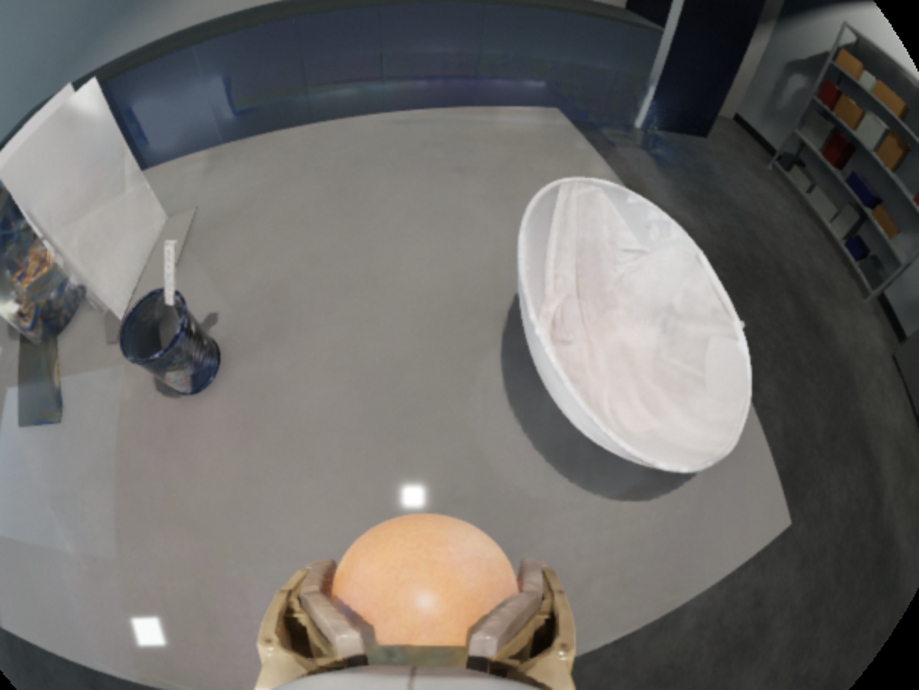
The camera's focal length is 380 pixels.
Determine the axial distance between the fingertips and the white bowl @ (735, 362). I need it in centimetres.
Answer:
16 centimeters from the fingertips.
What's the along-axis gap between the gripper tips and the utensil @ (170, 246) (centimetres)?
Answer:
Roughly 12 centimeters ahead of the tips.
Per the end effector's camera, does it need to go up or down to point at the utensil @ (170, 246)?
Answer:
It has to go up to point at the utensil @ (170, 246).
Please give the horizontal and the vertical move that line up the jaws with the dark cup @ (142, 327). I need it in centimetres.
Answer:
34 centimeters left and 15 centimeters up, then it's aligned.
Project the fingertip-to-white cloth @ (591, 322) vector onto the approach axis: how long is it (centimetres)?
Answer:
About 23 centimeters along the axis.
In the wrist view, how should the gripper be shifted to sit in line with the white bowl @ (735, 362) (centimetres)?
Answer:
35 centimeters right and 11 centimeters up to line up with the white bowl @ (735, 362).
The white cloth @ (591, 322) — how much sideways and how much up or down to line up (centimetres)?
Answer:
19 centimeters right and 16 centimeters up to line up with the white cloth @ (591, 322).
